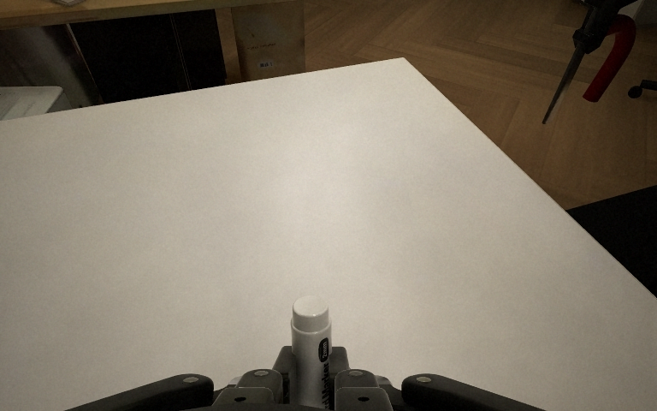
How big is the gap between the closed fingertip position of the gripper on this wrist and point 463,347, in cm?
22.5

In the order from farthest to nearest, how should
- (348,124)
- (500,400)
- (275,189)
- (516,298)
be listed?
(348,124) → (275,189) → (516,298) → (500,400)

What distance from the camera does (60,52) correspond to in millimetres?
1552

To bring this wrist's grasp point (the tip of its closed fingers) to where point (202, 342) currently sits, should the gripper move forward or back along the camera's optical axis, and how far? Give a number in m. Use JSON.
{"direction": "forward", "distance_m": 0.180}

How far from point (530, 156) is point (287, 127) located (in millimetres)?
1436

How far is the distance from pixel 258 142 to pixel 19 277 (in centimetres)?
29.2

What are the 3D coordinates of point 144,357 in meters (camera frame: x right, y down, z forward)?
(-0.151, 0.124, 0.326)

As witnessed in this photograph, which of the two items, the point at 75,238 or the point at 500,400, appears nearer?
the point at 500,400

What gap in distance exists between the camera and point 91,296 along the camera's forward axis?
0.36 metres

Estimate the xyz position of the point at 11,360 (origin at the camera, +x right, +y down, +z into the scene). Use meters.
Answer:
(-0.256, 0.125, 0.322)

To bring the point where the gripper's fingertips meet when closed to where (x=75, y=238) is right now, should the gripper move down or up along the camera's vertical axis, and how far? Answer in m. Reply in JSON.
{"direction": "up", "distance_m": 0.032}

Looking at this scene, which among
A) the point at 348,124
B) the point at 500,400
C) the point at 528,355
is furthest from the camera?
the point at 348,124

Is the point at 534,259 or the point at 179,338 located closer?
the point at 179,338

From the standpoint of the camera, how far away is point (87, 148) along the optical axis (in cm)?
50.9

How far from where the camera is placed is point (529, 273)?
39.2 cm

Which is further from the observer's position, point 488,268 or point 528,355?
point 488,268

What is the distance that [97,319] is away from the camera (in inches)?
13.68

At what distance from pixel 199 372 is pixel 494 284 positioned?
27.7 centimetres

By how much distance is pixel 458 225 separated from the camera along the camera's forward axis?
433 millimetres

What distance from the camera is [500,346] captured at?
340mm

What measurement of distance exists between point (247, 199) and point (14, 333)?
238 mm

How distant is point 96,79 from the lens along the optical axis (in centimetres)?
168.5

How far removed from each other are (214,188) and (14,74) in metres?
1.56

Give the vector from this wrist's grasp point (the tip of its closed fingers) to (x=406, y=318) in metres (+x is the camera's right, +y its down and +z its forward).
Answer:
(0.076, 0.034, 0.200)

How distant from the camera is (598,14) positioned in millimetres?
437

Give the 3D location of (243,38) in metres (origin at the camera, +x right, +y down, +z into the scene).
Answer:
(-0.364, -0.712, 1.702)

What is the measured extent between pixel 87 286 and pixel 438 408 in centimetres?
37.1
